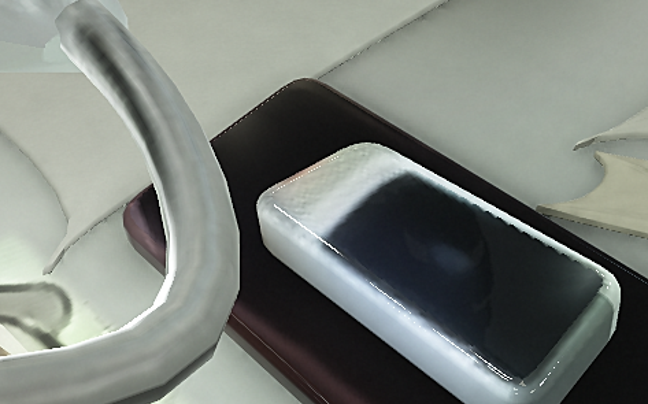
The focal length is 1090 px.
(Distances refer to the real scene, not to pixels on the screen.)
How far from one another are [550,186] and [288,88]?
7.9 centimetres

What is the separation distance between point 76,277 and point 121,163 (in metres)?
0.039

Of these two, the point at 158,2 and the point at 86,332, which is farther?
the point at 158,2

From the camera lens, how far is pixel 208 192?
0.102 meters

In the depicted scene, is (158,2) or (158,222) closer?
(158,222)

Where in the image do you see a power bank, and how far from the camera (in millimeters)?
(432, 300), 235 millimeters

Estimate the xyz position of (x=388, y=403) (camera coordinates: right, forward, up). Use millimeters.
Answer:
(14, 240, -44)

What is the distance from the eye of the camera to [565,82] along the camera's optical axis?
1.055 ft

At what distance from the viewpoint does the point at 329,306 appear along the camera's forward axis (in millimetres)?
260

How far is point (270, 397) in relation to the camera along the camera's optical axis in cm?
25.7

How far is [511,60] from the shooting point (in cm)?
33.0

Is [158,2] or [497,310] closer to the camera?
[497,310]

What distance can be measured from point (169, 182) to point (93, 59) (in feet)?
0.060

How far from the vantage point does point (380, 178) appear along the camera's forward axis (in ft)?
0.855

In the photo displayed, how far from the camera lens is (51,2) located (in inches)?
4.56

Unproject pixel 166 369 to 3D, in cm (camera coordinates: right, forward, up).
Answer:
(-1.3, 8.9, -1.3)

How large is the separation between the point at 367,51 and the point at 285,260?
100 mm

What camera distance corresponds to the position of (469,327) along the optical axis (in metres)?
0.229
